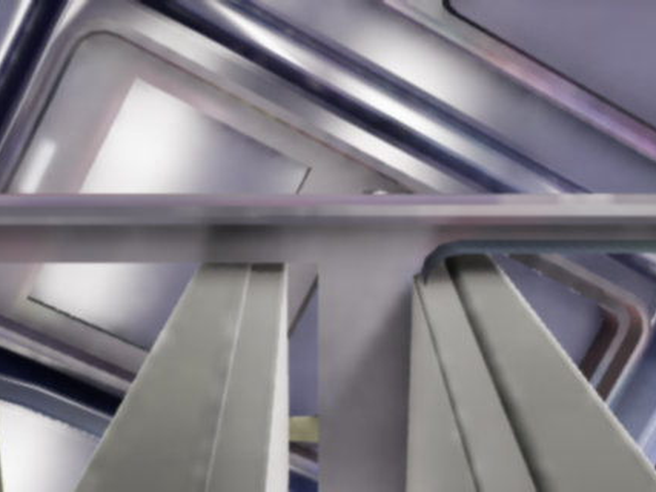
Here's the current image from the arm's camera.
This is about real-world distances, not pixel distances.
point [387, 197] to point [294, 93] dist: 7.1cm
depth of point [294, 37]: 13.8cm
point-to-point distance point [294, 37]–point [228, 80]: 1.2cm
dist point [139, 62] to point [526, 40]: 6.1cm
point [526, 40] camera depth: 14.9cm
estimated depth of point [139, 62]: 13.7cm
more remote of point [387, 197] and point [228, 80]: point [228, 80]
